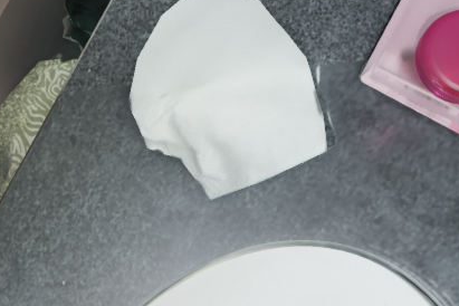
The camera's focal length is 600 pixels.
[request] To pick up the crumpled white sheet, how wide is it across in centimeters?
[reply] About 14 centimeters across.
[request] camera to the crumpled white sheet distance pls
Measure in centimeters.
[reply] The crumpled white sheet sits about 49 centimeters away.
